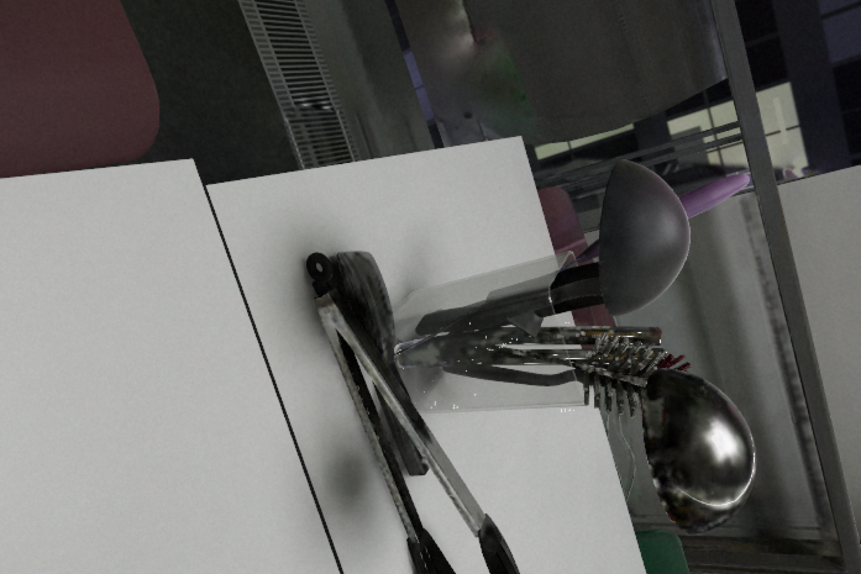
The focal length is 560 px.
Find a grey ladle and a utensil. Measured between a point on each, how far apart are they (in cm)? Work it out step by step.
Grey ladle: at (650, 216), depth ≈ 29.6 cm
Utensil: at (605, 356), depth ≈ 40.3 cm
Offset in the image plane ≈ 9.0 cm
Depth offset = 40.3 − 29.6 = 10.7 cm
Total distance = √(offset in the image plane² + depth offset²) = √(9.0² + 10.7²) = 14.0 cm
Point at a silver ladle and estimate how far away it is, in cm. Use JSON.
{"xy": [694, 494], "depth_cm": 27.8}
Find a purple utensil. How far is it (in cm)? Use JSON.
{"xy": [694, 196], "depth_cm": 44.1}
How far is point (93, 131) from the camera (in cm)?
63.3
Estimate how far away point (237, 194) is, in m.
0.398
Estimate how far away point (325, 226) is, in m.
0.475
